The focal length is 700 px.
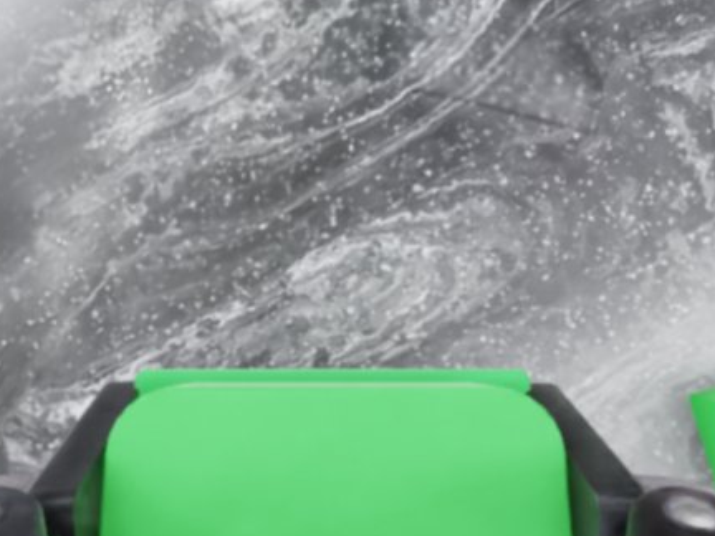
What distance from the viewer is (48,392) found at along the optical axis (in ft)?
0.736

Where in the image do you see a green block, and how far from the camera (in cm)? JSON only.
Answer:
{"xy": [275, 452], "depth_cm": 9.3}

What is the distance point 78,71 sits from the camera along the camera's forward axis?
226mm

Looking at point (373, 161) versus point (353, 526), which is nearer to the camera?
point (353, 526)

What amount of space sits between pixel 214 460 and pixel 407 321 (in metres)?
0.139

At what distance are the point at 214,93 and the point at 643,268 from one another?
149mm

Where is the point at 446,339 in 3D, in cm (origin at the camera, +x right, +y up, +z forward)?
(2.7, -2.2, 22.7)

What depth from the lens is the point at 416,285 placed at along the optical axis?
8.94 inches

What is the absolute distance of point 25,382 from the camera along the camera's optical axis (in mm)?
224

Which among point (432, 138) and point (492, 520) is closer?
point (492, 520)

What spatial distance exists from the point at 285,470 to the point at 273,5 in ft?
0.583

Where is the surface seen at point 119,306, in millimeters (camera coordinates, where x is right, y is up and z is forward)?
(-77, -12, 225)

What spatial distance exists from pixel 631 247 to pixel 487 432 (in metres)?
0.154

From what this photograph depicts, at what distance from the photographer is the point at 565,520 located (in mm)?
94

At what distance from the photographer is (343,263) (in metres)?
0.227

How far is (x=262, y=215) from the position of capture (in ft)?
0.743

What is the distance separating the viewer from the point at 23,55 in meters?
0.226
